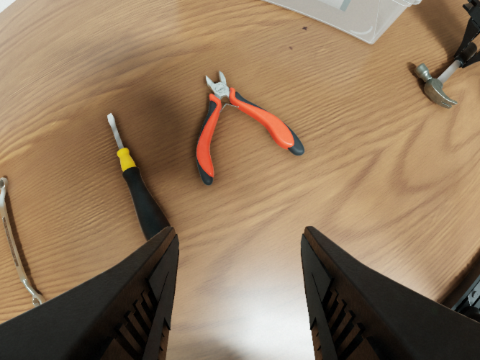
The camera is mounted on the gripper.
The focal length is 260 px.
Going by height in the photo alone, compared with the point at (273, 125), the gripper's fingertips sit lower.
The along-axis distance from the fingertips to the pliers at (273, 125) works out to 145 mm.
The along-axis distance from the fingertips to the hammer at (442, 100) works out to 172 mm.
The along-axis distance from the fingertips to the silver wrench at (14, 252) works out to 57 mm.
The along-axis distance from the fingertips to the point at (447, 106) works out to 174 mm.
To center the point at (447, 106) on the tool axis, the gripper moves 259 mm right and 19 mm up.
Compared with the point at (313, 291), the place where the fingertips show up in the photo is higher.
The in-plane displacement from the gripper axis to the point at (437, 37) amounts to 302 mm right and 110 mm up.
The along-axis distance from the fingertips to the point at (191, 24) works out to 239 mm.
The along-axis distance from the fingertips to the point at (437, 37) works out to 260 mm.
